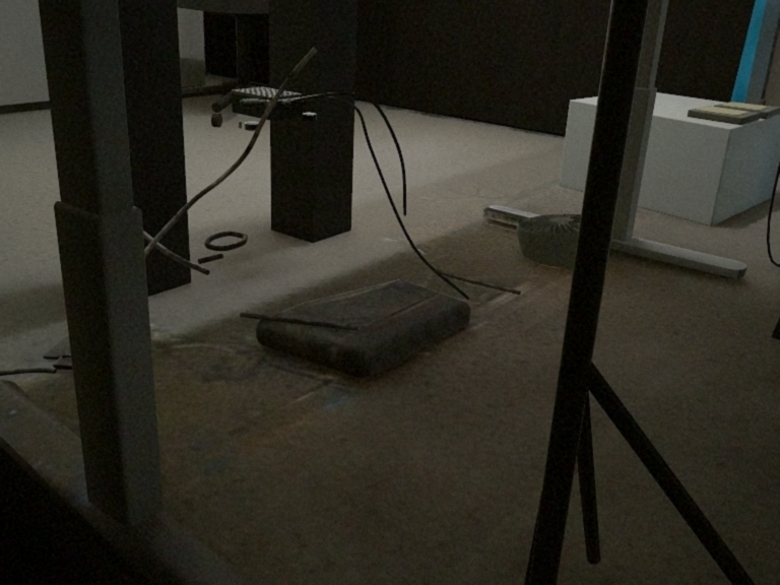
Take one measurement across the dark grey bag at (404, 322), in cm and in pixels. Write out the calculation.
True size: about 35.6 cm
Opposite edges: (283, 352), (470, 307)
Size in the image = sqrt((470 - 283)^2 + (352 - 307)^2) = 192 px
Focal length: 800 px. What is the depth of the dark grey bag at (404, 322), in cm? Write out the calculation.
Depth = focal length * true size / size in the image = 800 * 35.6 / 192 = 148.3 cm
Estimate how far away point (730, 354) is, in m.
1.44
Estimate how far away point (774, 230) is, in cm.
219.1
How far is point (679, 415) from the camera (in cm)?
123.0
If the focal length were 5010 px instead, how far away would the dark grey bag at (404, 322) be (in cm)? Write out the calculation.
Depth = focal length * true size / size in the image = 5010 * 35.6 / 192 = 928.9 cm
